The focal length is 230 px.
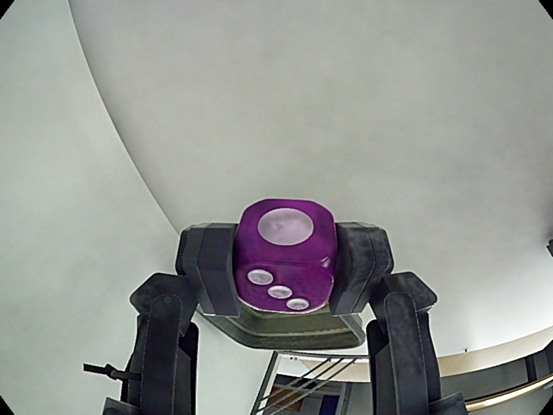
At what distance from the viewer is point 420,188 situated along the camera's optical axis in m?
0.144

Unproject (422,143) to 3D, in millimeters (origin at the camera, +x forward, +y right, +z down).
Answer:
(126, 96, -42)

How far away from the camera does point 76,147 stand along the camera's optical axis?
0.155m

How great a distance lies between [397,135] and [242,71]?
0.110 metres

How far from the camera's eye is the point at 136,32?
12.9 cm

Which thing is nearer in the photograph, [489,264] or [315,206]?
[315,206]

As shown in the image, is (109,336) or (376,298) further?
(109,336)

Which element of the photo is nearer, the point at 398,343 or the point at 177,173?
the point at 398,343

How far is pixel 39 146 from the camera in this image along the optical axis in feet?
0.391

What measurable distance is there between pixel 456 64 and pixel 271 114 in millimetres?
129

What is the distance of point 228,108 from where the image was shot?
15.4cm

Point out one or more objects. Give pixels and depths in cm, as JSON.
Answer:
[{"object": "purple die", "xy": [277, 280], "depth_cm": 7.7}]

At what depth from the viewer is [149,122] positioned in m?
0.180

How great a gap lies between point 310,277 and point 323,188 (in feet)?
0.344

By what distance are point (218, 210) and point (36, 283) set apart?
186mm

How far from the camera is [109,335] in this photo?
153mm

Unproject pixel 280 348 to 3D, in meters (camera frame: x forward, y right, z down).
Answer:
(0.232, 0.005, 0.163)

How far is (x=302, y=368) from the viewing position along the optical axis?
1.636ft
